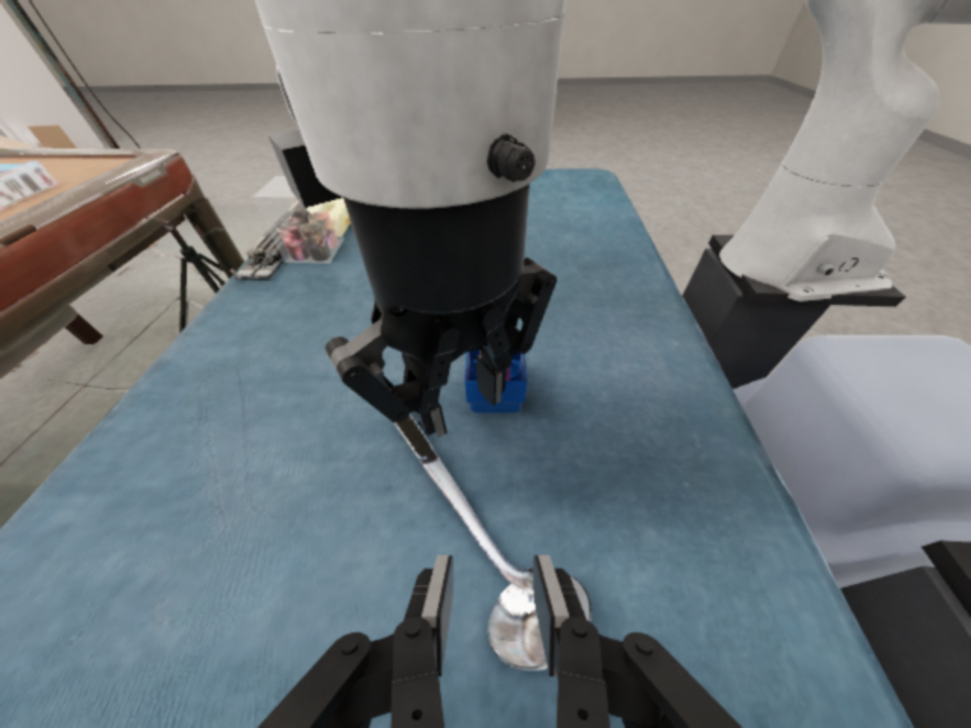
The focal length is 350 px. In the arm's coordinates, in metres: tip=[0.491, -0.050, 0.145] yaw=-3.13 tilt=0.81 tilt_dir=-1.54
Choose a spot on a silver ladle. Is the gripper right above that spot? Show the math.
Silver ladle: at (507, 621)
Going straight down, the gripper lands at: (493, 623)
Error right in the image ≈ 0.011 m
Error up in the image ≈ 0.002 m
Image right, in the arm's axes = (cos(yaw), sin(yaw)) = (cos(-3.13), sin(-3.13)) = (-1.000, -0.012)
Image up, in the arm's axes = (-sin(yaw), cos(yaw)) = (0.012, -1.000)
Move = error right · image right + error up · image up = 0.011 · (-1.000, -0.012) + 0.002 · (0.012, -1.000) = (-0.011, -0.002) m
New position = tip + move = (0.491, -0.050) + (-0.011, -0.002) = (0.480, -0.052) m
Length of the move = √((-0.011)² + (-0.002)²) = 0.011 m
Lined up (within 0.02 m)? 0.011 < 0.02, so yes
